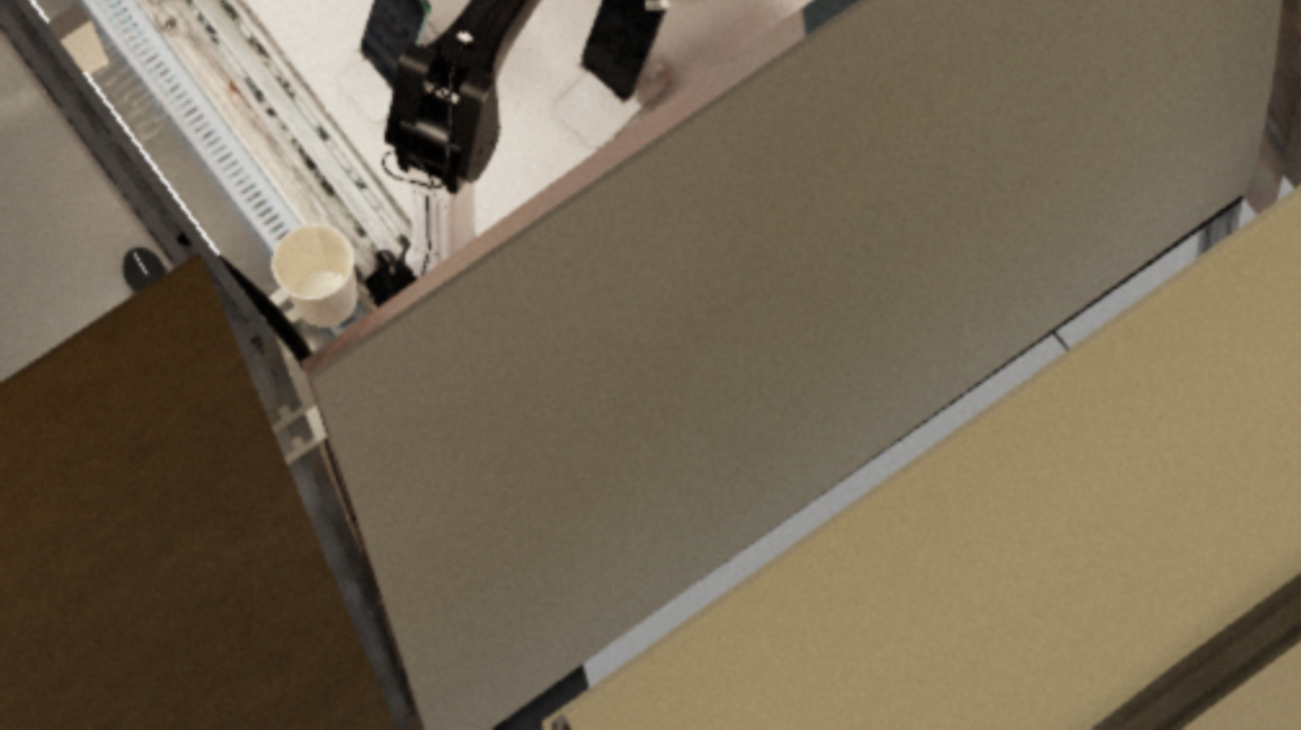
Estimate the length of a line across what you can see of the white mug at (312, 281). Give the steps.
Actual size ~ 10.7 cm
Edge pixels: (312, 224), (312, 325)
Apparent size = 325 - 224 = 101 px
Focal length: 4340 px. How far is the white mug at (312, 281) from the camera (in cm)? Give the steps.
Distance from the camera = focal length * actual size / apparent size = 4340 * 10.7 / 101 = 459.8 cm
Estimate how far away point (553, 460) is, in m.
3.863
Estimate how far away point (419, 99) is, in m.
4.030
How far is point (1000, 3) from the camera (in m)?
3.690
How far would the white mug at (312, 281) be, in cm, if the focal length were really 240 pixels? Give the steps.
Distance from the camera = focal length * actual size / apparent size = 240 * 10.7 / 101 = 25.4 cm
